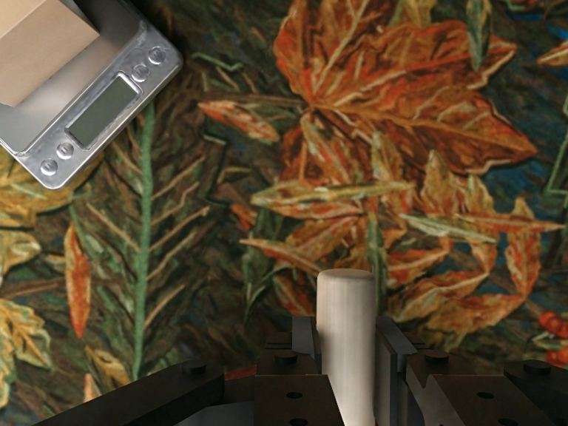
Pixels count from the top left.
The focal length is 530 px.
If I want the fingers aimed exactly at the silver kitchen scale at pixel (99, 106), how do I shift them without going forward, in mm?
Answer: 117 to the left; 90 up
Give me the depth of the silver kitchen scale at pixel (99, 106). I need it in mm. Leave out the unit.
Answer: 289
